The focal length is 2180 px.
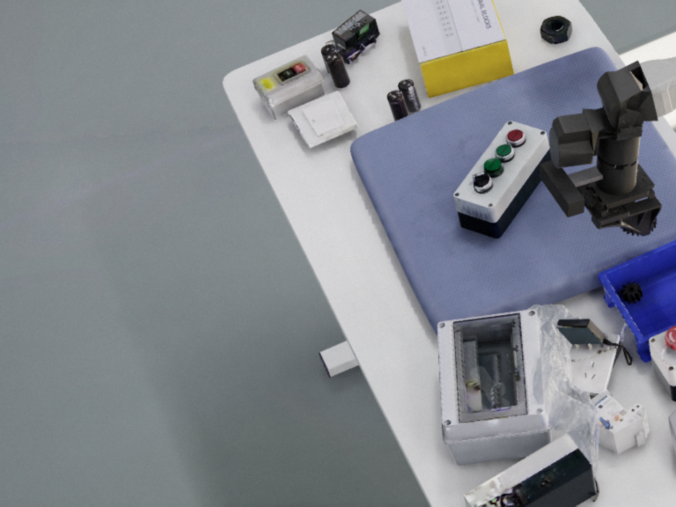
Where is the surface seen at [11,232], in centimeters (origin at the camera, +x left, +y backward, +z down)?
(68.7, -460.4, -4.3)

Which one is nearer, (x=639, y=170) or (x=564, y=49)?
(x=639, y=170)

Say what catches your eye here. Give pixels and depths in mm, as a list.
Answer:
- grey distribution box [474, 349]: 3059 mm
- black power adapter [590, 333]: 3085 mm

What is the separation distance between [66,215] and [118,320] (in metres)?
0.343

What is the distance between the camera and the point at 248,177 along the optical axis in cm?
456.5

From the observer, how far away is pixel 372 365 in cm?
321.0

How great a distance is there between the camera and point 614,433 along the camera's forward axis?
9.765 ft

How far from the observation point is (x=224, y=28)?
4.896 m

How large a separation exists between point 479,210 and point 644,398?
0.388m

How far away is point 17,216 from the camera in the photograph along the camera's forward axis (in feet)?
15.198

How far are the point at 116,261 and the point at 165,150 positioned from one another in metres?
0.317

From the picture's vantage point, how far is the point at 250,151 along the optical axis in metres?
4.615

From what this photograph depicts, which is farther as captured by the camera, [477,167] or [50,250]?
[50,250]

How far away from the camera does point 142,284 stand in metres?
4.424

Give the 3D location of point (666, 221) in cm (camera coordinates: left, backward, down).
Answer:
(-48.6, -322.0, -4.7)

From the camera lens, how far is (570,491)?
115.65 inches

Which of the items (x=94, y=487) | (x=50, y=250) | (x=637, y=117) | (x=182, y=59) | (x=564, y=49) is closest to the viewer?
(x=637, y=117)

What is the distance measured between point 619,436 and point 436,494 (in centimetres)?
26.7
